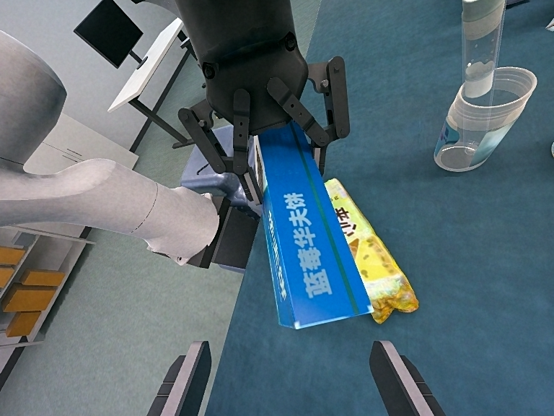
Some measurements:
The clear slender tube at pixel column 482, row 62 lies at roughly fifteen centimetres from the camera.
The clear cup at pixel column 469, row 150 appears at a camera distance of twenty-two centimetres.
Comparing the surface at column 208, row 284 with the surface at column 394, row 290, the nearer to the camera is the surface at column 394, row 290.
